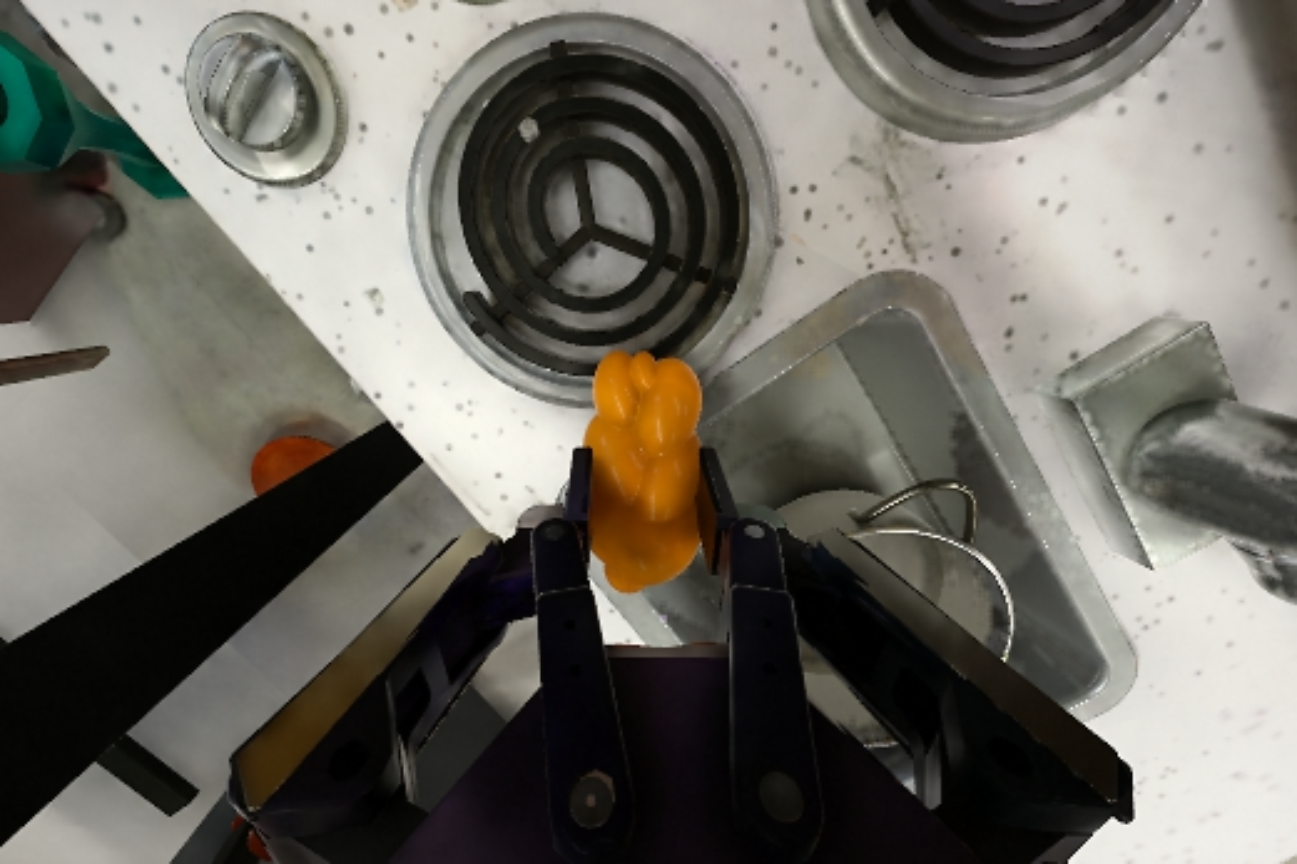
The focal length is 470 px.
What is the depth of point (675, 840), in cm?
6.5
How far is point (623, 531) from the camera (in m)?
0.15
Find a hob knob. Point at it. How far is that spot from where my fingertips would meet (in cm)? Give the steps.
Where the fingertips would meet: at (643, 473), depth: about 16.3 cm
Hob knob: at (250, 73), depth: about 15.1 cm
Ahead = object depth - fingertip depth = 15.1 - 16.3 = -1.2 cm
Right of the fingertips: about -12.5 cm
Down from the fingertips: about -12.8 cm
Straight-line distance = sqrt(ahead^2 + right^2 + down^2) = sqrt((-1.2)^2 + (-12.5)^2 + (-12.8)^2) = 17.9 cm
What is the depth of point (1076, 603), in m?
0.22
